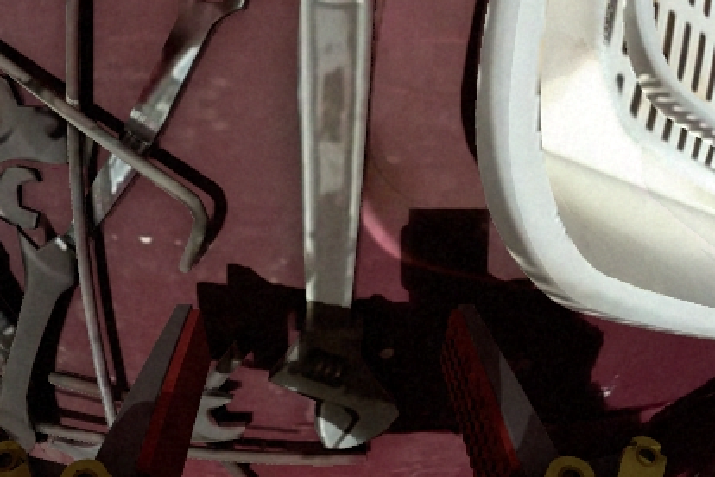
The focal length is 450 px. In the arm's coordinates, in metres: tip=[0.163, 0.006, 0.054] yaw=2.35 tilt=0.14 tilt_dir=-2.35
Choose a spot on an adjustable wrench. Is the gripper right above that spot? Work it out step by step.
Adjustable wrench: pixel (366, 400)
Spot straight below the gripper: (324, 294)
Error right in the image ≈ 0.019 m
Error up in the image ≈ -0.049 m
Image right, in the arm's axes = (cos(yaw), sin(yaw)) = (cos(2.35), sin(2.35)) = (-0.703, 0.711)
Image up, in the arm's axes = (-sin(yaw), cos(yaw)) = (-0.711, -0.703)
Move = error right × image right + error up × image up = 0.019 × (-0.703, 0.711) + (-0.049) × (-0.711, -0.703) = (0.021, 0.048) m
New position = tip + move = (0.163, 0.006) + (0.021, 0.048) = (0.184, 0.054) m
Distance to move = √(0.021² + 0.048²) = 0.052 m
Lined up (within 0.02 m)? 0.052 ≥ 0.02, so no
